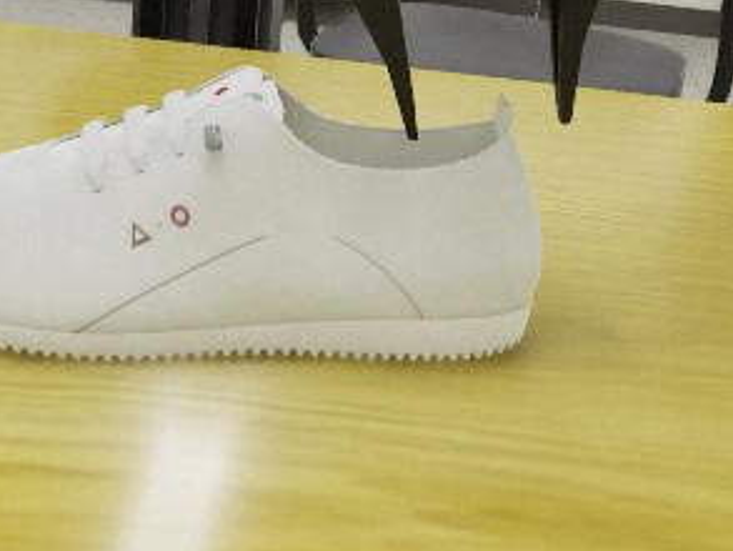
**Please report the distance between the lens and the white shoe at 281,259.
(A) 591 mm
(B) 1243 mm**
(A)

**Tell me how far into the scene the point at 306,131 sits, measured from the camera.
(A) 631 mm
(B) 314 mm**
(A)

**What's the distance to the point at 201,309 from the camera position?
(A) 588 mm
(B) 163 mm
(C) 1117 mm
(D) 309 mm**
(A)

